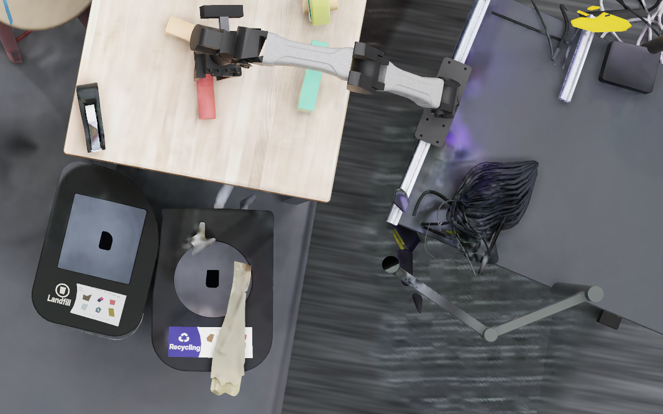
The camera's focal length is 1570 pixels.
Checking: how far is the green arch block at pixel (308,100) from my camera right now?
3.41 m
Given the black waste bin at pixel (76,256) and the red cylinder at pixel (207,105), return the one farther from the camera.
the black waste bin
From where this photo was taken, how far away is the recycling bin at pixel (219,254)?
4.14 m
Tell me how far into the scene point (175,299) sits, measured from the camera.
3.92 m
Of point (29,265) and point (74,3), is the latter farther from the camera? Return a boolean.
false
